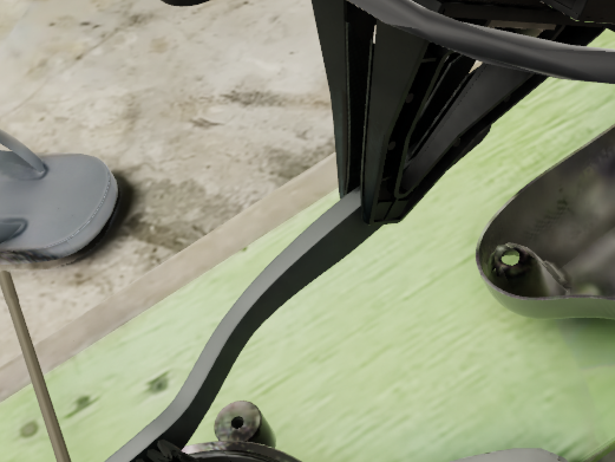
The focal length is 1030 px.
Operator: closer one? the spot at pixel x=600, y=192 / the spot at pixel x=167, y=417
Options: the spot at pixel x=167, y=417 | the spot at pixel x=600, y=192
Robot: the spot at pixel x=167, y=417
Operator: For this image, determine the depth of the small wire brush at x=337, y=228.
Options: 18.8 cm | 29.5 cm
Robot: 29.5 cm
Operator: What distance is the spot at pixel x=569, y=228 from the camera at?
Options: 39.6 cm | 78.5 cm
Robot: 39.6 cm
